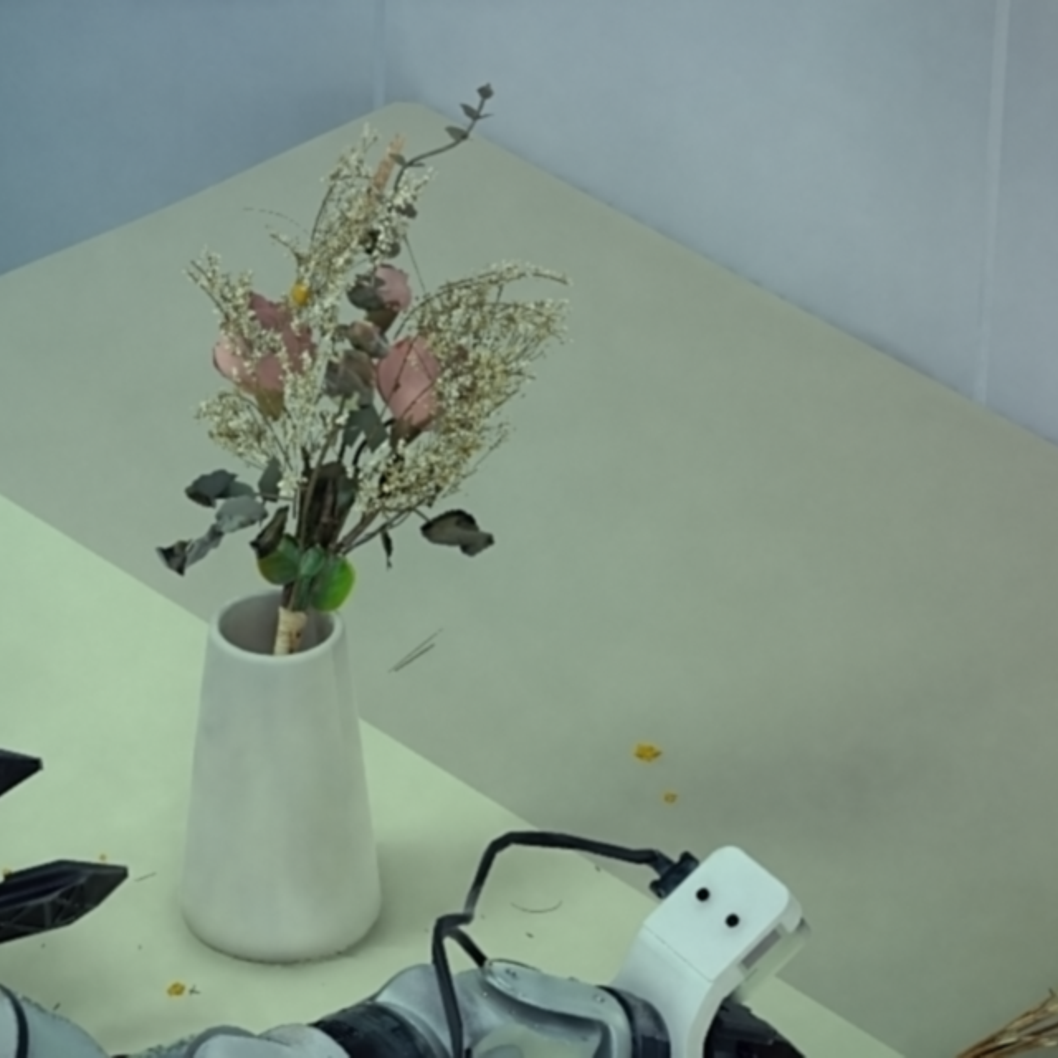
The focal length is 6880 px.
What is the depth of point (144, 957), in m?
2.797
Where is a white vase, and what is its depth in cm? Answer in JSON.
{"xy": [288, 723], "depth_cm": 274.3}
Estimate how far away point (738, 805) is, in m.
2.893
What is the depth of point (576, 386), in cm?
318.9
